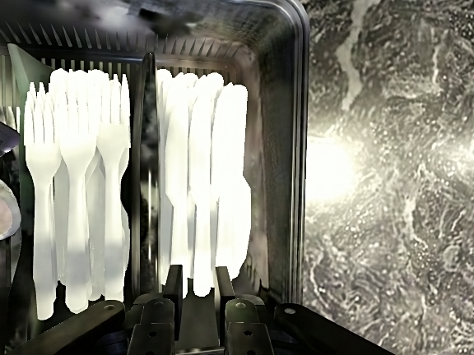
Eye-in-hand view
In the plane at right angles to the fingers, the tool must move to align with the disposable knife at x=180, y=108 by 0.013 meters to the left and 0.098 meters up.
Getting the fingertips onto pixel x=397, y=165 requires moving 0.195 meters to the right, 0.052 meters up and 0.147 meters forward.
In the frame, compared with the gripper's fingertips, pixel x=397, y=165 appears higher.
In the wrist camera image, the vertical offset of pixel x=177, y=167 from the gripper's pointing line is 0.057 meters up.
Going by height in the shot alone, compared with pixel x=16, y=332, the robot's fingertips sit higher.
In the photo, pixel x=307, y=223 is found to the right of the gripper.
